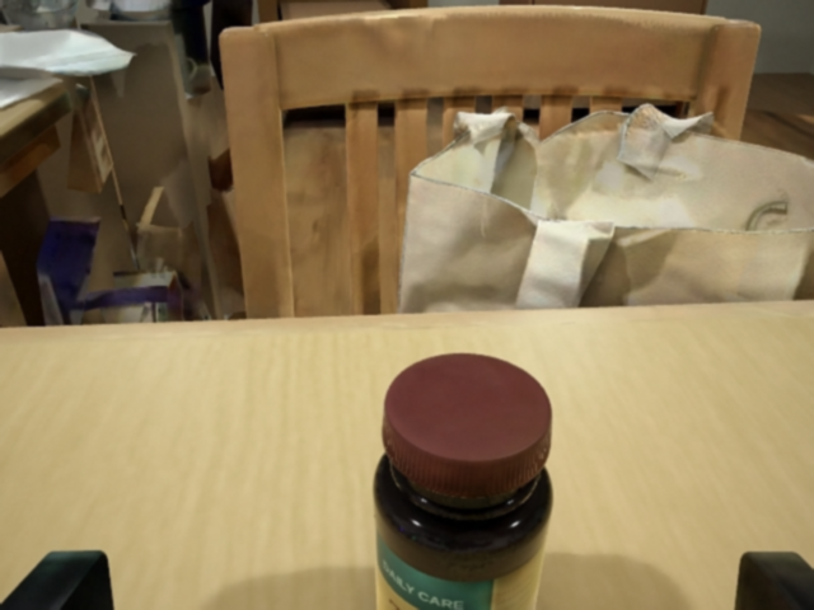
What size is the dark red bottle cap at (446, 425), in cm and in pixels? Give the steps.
Actual size ≈ 3.9 cm
Edge pixels: (383, 425), (551, 425)
Apparent size = 551 − 383 = 168 px
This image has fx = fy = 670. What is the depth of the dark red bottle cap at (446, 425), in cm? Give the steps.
Depth = focal length × actual size ÷ apparent size = 670 × 3.9 ÷ 168 = 15.6 cm
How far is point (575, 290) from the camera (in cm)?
39.7
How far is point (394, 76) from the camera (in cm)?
59.8
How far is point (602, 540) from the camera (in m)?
0.24
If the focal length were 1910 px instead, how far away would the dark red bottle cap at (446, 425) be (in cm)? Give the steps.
Depth = focal length × actual size ÷ apparent size = 1910 × 3.9 ÷ 168 = 44.3 cm
